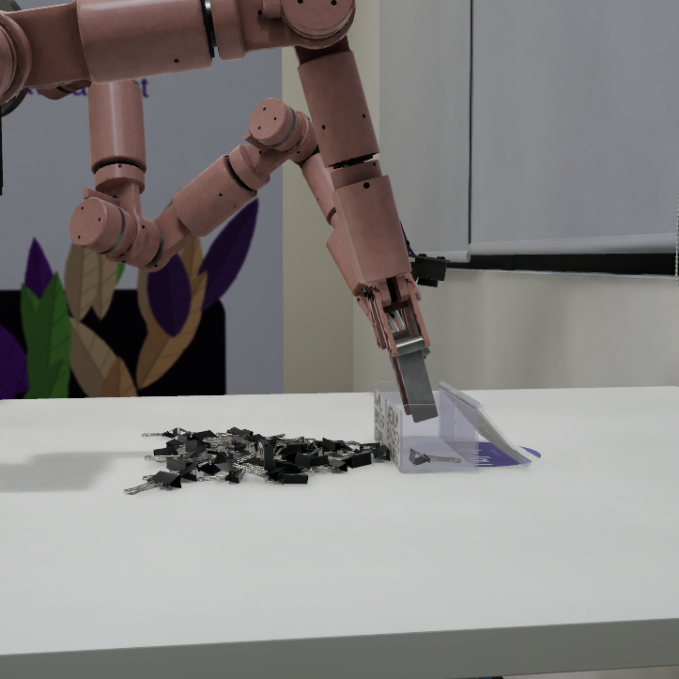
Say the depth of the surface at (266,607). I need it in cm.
Approximately 54.5 cm.

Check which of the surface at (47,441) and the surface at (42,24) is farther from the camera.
The surface at (47,441).

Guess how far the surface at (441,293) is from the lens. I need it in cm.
Approximately 279.6 cm.

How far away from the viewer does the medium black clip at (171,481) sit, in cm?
Approximately 82.0 cm.

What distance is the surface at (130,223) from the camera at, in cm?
Approximately 136.5 cm.

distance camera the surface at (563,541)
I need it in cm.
Approximately 67.2 cm.

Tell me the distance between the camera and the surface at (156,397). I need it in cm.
Approximately 136.3 cm.

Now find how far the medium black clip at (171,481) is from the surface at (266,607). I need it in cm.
Approximately 29.2 cm.

